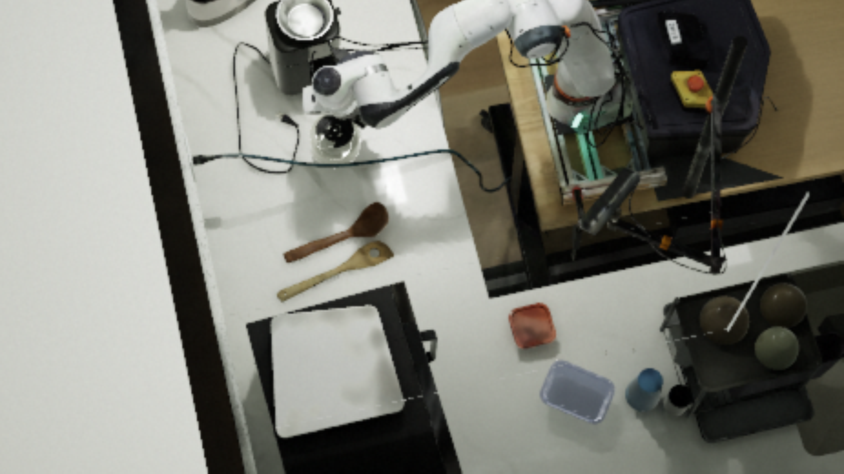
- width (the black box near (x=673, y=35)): 0.10 m
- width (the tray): 0.26 m
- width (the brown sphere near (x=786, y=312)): 0.10 m
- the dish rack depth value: 4.27 m
